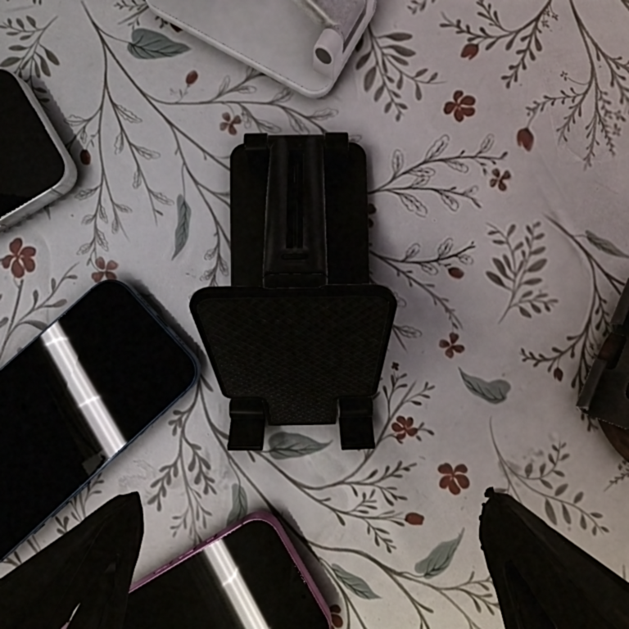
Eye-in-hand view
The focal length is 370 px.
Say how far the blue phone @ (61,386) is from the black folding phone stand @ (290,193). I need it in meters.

0.148 m.

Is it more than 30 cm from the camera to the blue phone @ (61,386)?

Nope.

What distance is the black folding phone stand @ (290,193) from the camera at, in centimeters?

16.3 cm.

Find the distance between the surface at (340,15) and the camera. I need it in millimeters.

175 mm.

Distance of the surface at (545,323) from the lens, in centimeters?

19.8 cm.

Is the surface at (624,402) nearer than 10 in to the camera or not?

Yep.

